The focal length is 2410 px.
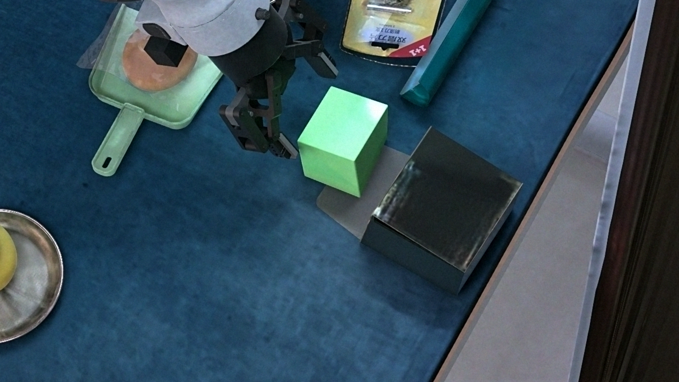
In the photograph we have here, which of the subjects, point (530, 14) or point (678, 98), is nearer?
point (678, 98)

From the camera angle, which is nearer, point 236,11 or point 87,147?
point 236,11

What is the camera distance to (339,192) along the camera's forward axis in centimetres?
234.2

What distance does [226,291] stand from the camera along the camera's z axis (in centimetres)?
230.8

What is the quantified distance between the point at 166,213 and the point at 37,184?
0.131m

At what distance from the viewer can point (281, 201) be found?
2342 mm

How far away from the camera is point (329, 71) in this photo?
7.571 ft

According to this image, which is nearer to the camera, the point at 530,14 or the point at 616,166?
the point at 616,166

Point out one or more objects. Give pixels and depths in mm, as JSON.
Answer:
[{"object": "green block", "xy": [350, 162], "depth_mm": 2277}, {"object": "black box", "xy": [457, 222], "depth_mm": 2237}, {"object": "teal trough", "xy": [460, 27], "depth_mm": 2350}]

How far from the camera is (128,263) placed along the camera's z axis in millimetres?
2322

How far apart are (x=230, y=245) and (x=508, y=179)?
281 mm

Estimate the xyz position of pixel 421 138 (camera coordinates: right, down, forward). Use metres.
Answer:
(0.081, -0.052, 2.363)

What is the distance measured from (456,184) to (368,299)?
14.7cm

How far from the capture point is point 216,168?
2357 mm

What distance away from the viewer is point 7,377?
2282mm

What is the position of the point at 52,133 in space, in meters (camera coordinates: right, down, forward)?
(-0.283, -0.056, 2.375)

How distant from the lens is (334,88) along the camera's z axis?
231.2cm

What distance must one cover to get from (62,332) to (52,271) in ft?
0.202
